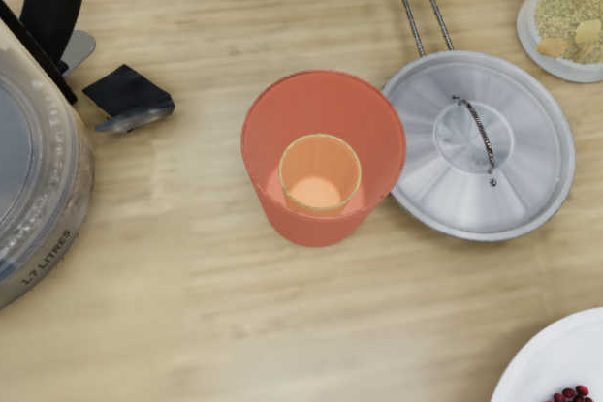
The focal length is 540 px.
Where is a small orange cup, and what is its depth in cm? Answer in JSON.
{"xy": [325, 188], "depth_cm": 31.5}
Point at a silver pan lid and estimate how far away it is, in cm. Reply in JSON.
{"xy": [516, 175], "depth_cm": 30.3}
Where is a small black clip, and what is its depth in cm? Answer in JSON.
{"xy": [150, 103], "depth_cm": 31.6}
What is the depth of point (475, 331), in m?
0.294
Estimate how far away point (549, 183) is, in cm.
30.8
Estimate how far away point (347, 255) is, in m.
0.306
